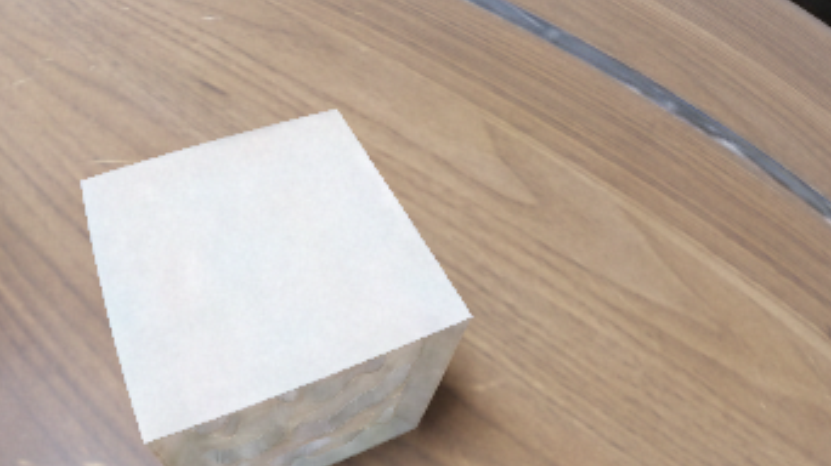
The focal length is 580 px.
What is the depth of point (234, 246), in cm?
9.2
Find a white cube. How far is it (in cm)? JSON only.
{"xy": [263, 246], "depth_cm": 9.3}
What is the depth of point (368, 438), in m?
0.126
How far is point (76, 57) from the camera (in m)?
0.202
